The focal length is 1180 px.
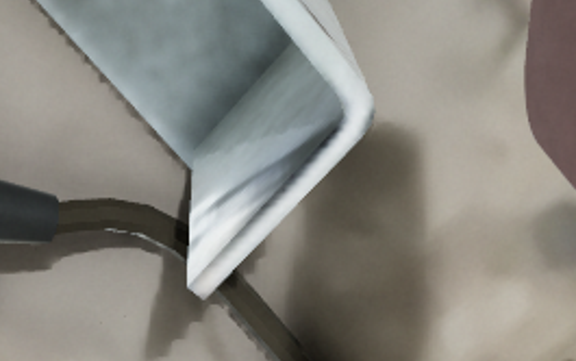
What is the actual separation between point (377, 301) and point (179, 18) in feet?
0.25

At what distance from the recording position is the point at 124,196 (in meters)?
0.25

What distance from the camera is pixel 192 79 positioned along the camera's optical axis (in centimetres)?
24.1

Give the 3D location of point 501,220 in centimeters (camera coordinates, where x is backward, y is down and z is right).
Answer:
(-25.9, 0.9, 4.7)

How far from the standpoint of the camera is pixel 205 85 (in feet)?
0.79

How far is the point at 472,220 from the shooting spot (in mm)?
259

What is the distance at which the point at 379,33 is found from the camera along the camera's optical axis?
24.4 cm

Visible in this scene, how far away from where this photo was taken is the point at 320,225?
257 mm

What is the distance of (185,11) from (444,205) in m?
0.07

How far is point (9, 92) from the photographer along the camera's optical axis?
0.798 feet

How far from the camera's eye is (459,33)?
245mm

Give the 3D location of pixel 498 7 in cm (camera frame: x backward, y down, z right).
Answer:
(-24.4, -3.5, 4.3)

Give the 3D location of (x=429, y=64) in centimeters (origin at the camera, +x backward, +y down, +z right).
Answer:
(-24.7, -2.4, 2.9)

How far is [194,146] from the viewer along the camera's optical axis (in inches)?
9.69
